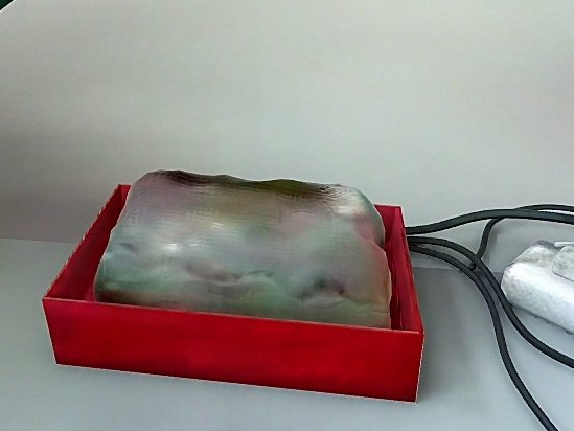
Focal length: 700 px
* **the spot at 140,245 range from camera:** 39.8cm
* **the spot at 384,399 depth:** 41.2cm
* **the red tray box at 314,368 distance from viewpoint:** 40.3cm
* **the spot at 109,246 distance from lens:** 39.9cm
